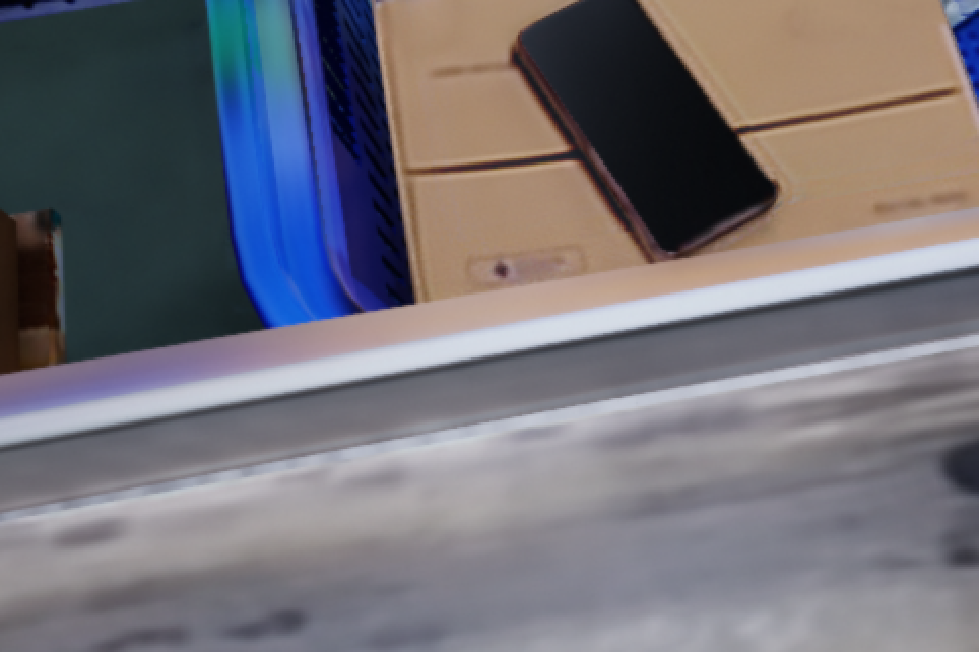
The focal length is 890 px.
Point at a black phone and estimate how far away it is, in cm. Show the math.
Pixel: (697, 169)
Edges: (589, 158), (699, 83)
Apparent size = sqrt((699 - 589)^2 + (158 - 83)^2) = 133 px
True size ≈ 7.7 cm
Depth = focal length * true size / apparent size = 890 * 7.7 / 133 = 51.5 cm
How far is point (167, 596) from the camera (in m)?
0.215
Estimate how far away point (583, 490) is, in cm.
21.9
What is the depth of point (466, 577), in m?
0.214
